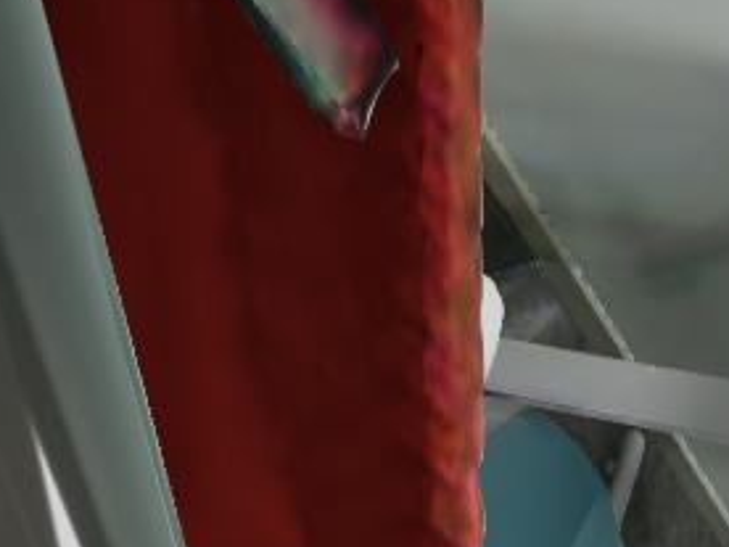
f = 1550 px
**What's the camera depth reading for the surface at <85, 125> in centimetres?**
26.4

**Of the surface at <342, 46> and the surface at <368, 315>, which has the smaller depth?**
surface at <342, 46>

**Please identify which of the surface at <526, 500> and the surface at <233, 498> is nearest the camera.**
surface at <233, 498>

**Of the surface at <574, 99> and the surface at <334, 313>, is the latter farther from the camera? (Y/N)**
N.

